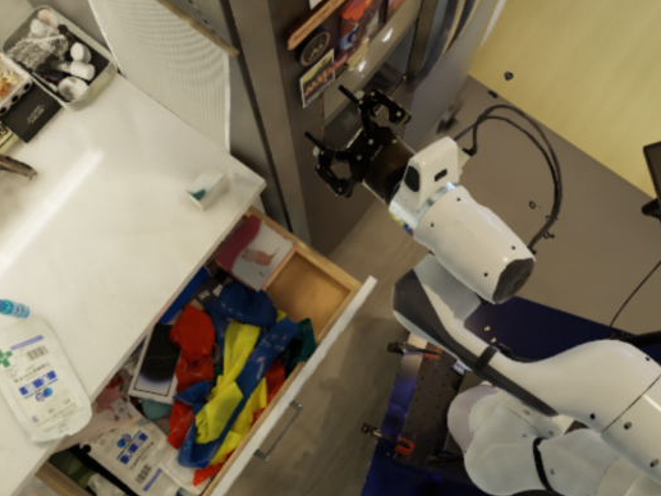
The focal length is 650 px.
<question>From where the camera sits, does the round fridge magnet located at <303, 54> lie nearer than the yellow band located at <220, 410>? Return a boolean.</question>
<answer>True</answer>
<question>From where the camera sits, does the white mesh panel located at <191, 83> lie nearer than the spot at <262, 426>? Return a boolean.</question>
<answer>True</answer>
<question>From where the camera sits, does the open white drawer located at <303, 283> lie nearer than the spot at <366, 257>? Return a boolean.</question>
<answer>True</answer>
<question>From where the camera sits, does the spot at <152, 194> lie nearer than the spot at <368, 336>? Return a boolean.</question>
<answer>True</answer>
<question>Judging from the image, how far is the open white drawer located at <303, 283> from the white mesh panel located at <191, 83>, in metres? Reply in plain English.</question>
<answer>Roughly 0.60 m in a straight line.</answer>
<question>What depth would a depth sensor at the camera report for the spot at <359, 225>, in metres? Reply in plain English.</question>
<answer>That's 2.34 m.</answer>
